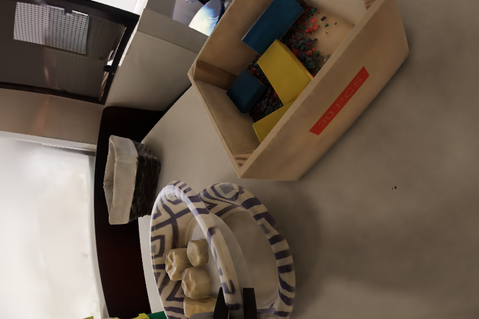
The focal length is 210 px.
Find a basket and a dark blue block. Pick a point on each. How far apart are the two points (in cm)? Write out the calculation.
Basket: at (136, 189), depth: about 33.6 cm
Dark blue block: at (244, 91), depth: about 18.0 cm
Offset across the image: about 22.3 cm
Depth offset = 33.6 - 18.0 = 15.6 cm
Distance = sqrt(offset across the image^2 + depth offset^2) = sqrt(22.3^2 + 15.6^2) = 27.2 cm
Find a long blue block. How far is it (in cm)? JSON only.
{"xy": [270, 26], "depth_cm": 15.6}
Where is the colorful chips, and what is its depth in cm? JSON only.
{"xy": [300, 45], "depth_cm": 15.9}
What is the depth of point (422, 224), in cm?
8.7
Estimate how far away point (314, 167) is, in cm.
15.1
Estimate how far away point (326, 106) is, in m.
0.10
